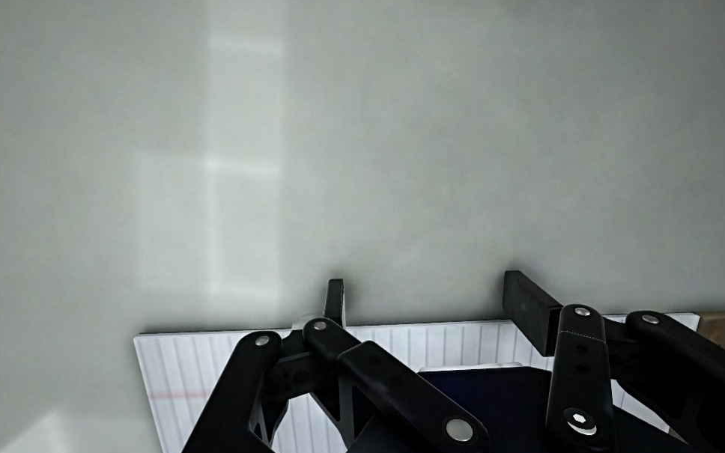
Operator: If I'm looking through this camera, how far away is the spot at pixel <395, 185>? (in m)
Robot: 0.145 m
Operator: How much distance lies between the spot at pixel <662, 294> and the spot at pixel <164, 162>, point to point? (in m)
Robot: 0.245 m
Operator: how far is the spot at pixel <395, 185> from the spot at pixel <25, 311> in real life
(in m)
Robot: 0.190 m
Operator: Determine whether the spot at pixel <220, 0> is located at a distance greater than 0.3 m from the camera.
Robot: no
